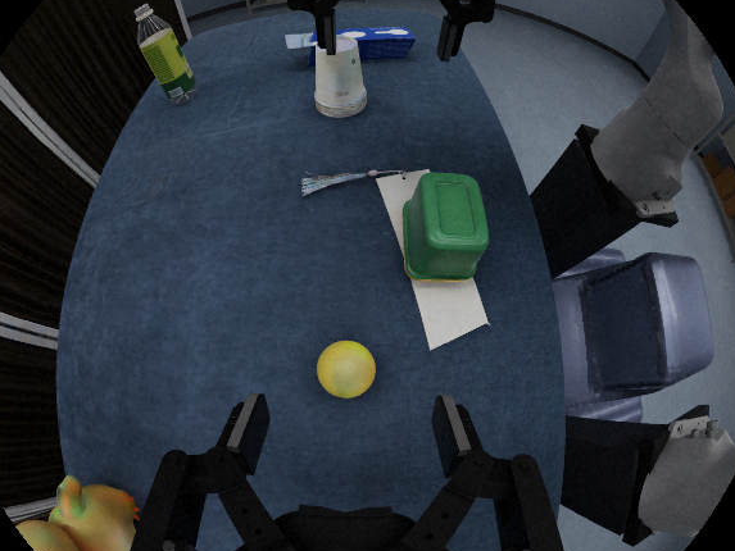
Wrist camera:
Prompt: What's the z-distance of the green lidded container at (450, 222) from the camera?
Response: 9.0 in.

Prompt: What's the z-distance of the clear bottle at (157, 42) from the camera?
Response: 10.6 in.

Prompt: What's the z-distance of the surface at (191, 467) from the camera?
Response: 3.3 in.

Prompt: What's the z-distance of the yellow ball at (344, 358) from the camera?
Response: 8.7 in.

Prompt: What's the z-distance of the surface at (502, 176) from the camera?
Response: 13.4 in.

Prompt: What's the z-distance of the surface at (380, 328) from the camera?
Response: 10.9 in.

